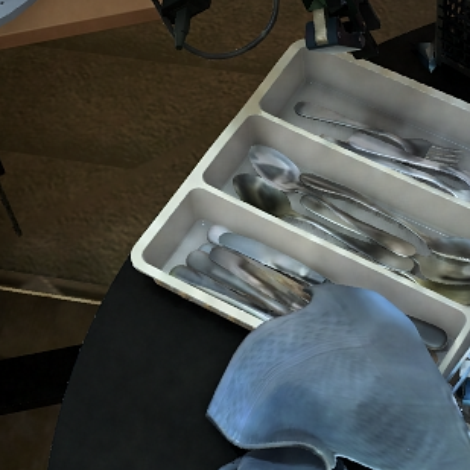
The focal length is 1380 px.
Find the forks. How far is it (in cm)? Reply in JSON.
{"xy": [417, 148], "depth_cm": 124.7}
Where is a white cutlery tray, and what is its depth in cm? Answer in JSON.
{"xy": [277, 130], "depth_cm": 122.8}
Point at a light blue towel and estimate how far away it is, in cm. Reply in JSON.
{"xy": [298, 388], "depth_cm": 104.3}
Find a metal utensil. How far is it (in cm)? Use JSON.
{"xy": [361, 142], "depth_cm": 125.1}
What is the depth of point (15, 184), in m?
2.182
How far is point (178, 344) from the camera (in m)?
1.161
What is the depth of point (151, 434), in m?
1.118
